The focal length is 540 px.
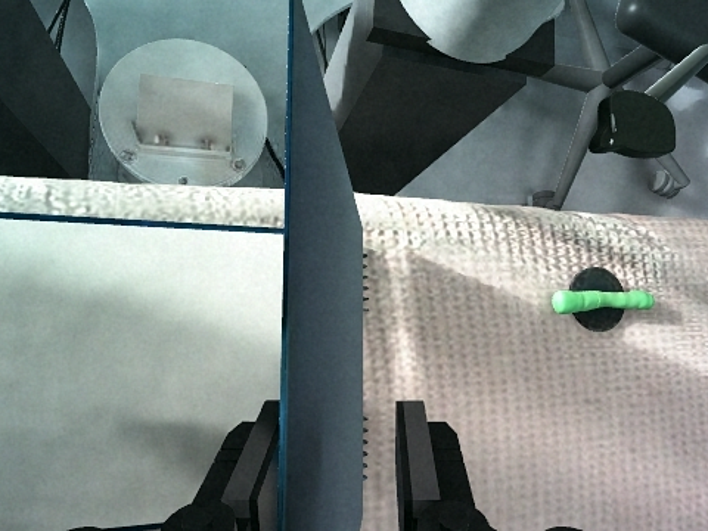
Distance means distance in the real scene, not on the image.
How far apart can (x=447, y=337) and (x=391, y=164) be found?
35.5 cm

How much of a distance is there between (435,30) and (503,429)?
335mm

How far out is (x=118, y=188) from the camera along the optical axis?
403 millimetres

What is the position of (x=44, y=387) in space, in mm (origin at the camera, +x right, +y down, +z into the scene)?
(-196, 78, 356)

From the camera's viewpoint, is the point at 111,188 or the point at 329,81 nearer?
the point at 111,188

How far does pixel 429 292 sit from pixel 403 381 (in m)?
0.074

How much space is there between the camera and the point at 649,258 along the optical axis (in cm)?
49.4

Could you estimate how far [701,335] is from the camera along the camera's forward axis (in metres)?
0.498

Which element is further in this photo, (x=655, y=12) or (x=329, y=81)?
(x=655, y=12)

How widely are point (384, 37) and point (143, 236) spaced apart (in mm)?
252

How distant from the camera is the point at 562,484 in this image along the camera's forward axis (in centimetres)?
44.6

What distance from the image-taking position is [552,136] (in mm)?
1378

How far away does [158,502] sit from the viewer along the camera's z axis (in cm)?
36.2

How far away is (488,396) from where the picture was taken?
44.0 centimetres

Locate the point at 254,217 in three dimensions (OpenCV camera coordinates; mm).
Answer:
(-75, -36, 415)

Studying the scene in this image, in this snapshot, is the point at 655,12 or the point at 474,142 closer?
the point at 655,12

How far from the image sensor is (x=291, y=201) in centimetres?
12.2
